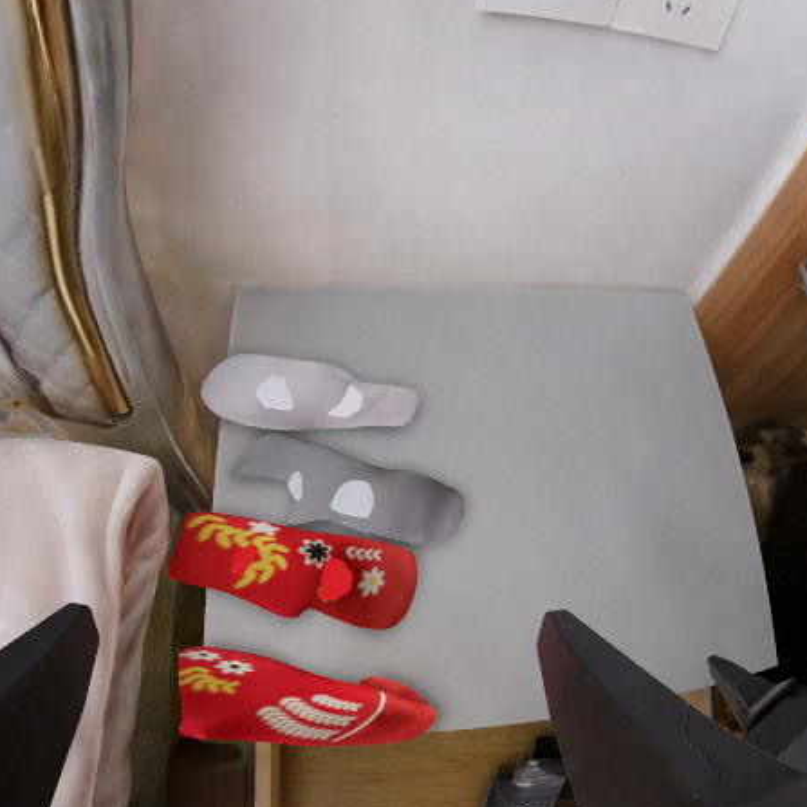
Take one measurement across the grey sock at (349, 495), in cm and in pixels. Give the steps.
True size ~ 16.2 cm
Endpoints: (234, 464), (458, 524)
Size in the image = sqrt((458 - 234)**2 + (524 - 464)**2) = 232 px
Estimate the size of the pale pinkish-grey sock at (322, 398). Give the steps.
True size ~ 16.1 cm
Endpoints: (204, 383), (414, 411)
Size in the image = sqrt((414 - 204)**2 + (411 - 383)**2) = 212 px
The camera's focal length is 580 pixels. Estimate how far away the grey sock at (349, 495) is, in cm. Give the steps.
Depth = focal length * true size / size in the image = 580 * 16.2 / 232 = 40.5 cm
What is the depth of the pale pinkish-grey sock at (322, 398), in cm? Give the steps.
Depth = focal length * true size / size in the image = 580 * 16.1 / 212 = 44.0 cm
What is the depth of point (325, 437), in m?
0.421
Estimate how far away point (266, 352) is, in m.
0.459
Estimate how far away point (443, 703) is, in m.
0.323
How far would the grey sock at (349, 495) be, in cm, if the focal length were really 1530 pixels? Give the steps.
Depth = focal length * true size / size in the image = 1530 * 16.2 / 232 = 106.8 cm
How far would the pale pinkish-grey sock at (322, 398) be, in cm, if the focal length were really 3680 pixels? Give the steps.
Depth = focal length * true size / size in the image = 3680 * 16.1 / 212 = 279.5 cm
